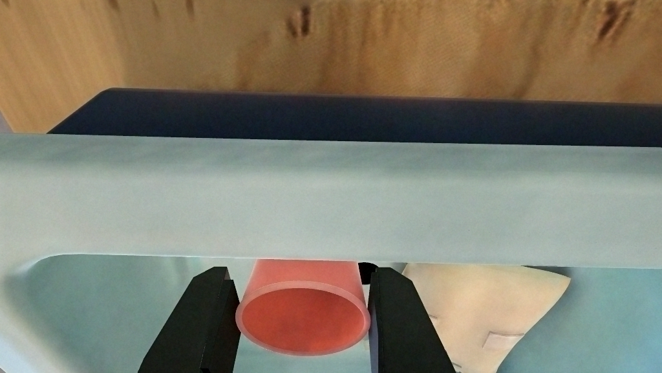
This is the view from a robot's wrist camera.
Between the spot at (461,288) and the spot at (224,223), which is at greater depth? Use a full sentence. Answer: Checking the spot at (461,288) against the spot at (224,223), the farther from the camera turns out to be the spot at (461,288).
If you measured straight from the spot at (41,204) to the spot at (147,195) with a ruler, what would you get? Round it. Use a full sentence. Answer: The spot at (41,204) and the spot at (147,195) are 2 cm apart.
Which is further into the scene, the spot at (656,278) or the spot at (613,173)? Use a full sentence. Answer: Ranking the spot at (656,278) and the spot at (613,173) by depth, the farther comes out as the spot at (656,278).
What's the depth of the spot at (41,204) in this frame? Round it. Use a full sentence. Answer: The distance between the camera and the spot at (41,204) comes out to 7 cm.
